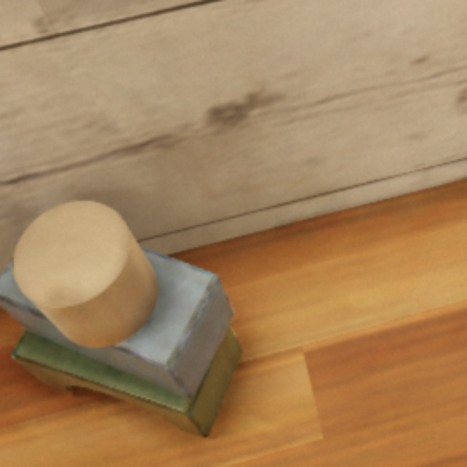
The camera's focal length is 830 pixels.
| the wooden cylinder at pixel (85, 258) width estimate | 2.9 cm. |
| the green arch block at pixel (199, 419) vs the wooden cylinder at pixel (85, 258) farther | The green arch block. |
| object length the wooden cylinder at pixel (85, 258) | 4.0 cm. |
